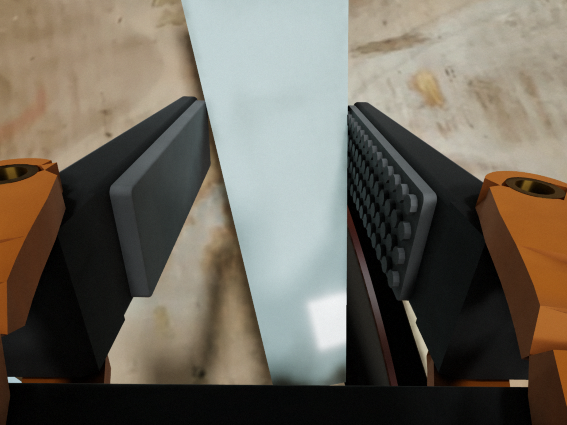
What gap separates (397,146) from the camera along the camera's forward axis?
7.0 cm

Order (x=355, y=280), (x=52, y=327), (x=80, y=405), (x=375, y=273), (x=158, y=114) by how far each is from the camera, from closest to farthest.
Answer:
(x=80, y=405) → (x=52, y=327) → (x=158, y=114) → (x=355, y=280) → (x=375, y=273)

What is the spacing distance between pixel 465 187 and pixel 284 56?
0.07 m

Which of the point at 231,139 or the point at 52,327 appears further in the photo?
the point at 231,139

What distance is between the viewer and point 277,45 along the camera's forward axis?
10.6cm

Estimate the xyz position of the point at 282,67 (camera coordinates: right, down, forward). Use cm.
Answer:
(0.0, -4.3, 10.5)

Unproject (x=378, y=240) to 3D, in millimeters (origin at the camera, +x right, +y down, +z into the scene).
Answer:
(19, 6, 71)

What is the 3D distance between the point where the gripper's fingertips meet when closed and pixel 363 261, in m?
0.09

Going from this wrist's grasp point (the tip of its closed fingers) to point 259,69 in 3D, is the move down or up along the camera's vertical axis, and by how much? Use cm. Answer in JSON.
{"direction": "up", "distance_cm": 1.8}

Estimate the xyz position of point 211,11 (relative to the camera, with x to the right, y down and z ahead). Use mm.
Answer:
(-22, -61, 108)

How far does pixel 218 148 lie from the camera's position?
9.9 centimetres

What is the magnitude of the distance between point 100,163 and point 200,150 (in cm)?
4.4

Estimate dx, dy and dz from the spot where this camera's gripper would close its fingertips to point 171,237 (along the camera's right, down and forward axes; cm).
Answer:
(-2.0, 2.9, -4.0)

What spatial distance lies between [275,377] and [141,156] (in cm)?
6.1

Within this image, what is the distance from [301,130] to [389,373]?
0.13 m

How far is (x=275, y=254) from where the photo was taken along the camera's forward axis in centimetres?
9.4

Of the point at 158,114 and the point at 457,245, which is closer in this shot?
the point at 457,245

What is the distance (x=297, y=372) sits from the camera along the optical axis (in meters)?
0.09

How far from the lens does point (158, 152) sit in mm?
63

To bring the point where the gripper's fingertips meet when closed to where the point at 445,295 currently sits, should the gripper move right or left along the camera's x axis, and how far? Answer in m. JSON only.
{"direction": "right", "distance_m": 0.024}

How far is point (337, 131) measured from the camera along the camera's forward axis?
101 mm

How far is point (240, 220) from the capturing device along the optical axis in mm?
95

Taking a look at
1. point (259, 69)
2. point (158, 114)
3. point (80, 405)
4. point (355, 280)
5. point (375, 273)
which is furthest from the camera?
point (375, 273)

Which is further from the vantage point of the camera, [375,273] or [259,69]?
[375,273]

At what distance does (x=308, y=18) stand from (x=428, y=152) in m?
0.07

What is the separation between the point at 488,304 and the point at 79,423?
42 millimetres

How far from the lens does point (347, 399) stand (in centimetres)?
2.2
